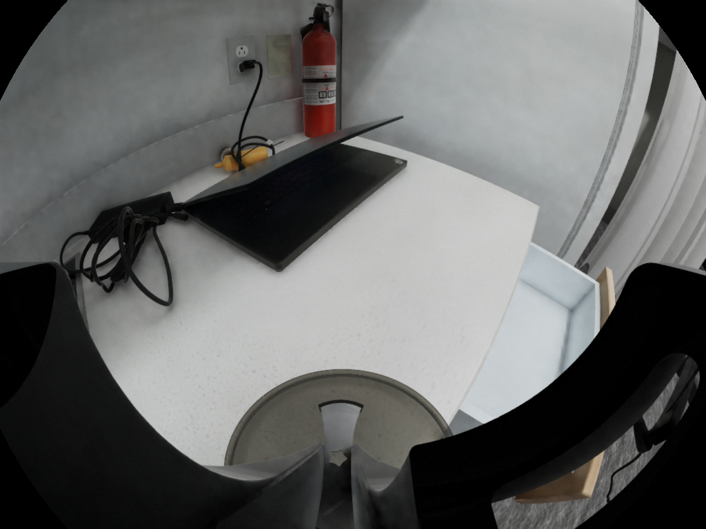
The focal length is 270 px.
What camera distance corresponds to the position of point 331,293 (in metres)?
0.276

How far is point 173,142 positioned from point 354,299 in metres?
0.481

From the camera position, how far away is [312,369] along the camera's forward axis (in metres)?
0.215

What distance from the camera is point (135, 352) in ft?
0.669

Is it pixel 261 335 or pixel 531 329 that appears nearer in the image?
pixel 261 335

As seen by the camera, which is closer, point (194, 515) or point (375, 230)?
point (194, 515)

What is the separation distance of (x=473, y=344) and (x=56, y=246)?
27.32 inches

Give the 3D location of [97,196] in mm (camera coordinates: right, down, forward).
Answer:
(-482, -128, 330)

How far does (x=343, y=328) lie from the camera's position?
24.6cm

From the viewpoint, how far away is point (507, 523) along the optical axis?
56.0 cm

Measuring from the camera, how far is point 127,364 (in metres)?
0.193

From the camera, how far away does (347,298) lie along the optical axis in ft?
0.892

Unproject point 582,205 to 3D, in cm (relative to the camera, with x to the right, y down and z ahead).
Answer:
(50.1, -12.9, 42.5)

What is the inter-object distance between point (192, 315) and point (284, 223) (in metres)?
0.162

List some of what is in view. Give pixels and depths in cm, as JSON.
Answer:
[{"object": "open black laptop", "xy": [317, 184], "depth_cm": 41.3}, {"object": "white panel", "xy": [589, 220], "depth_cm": 42.7}, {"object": "coiled black cable", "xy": [141, 229], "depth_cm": 27.4}, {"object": "red fire extinguisher", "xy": [320, 119], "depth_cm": 59.7}]

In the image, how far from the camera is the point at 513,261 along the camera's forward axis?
32.2cm

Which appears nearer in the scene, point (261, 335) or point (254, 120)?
point (261, 335)

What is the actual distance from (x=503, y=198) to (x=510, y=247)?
16.1 cm
